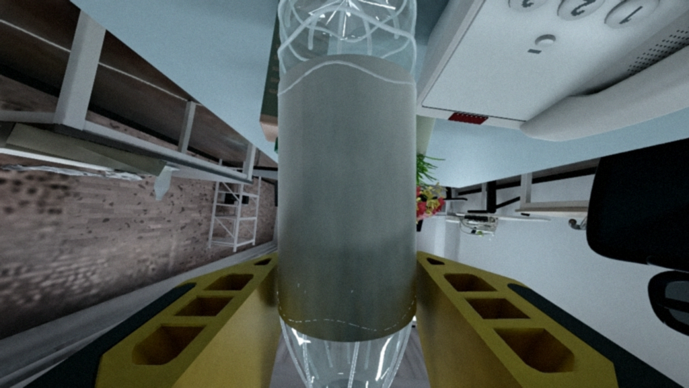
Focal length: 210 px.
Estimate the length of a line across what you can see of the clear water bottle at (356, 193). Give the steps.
Physical size ≈ 4.7 cm
Opposite edges: (277, 193), (416, 193)
Apparent size = 416 - 277 = 139 px
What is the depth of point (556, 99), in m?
0.170
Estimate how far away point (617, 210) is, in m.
0.660
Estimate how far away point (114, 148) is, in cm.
91.1
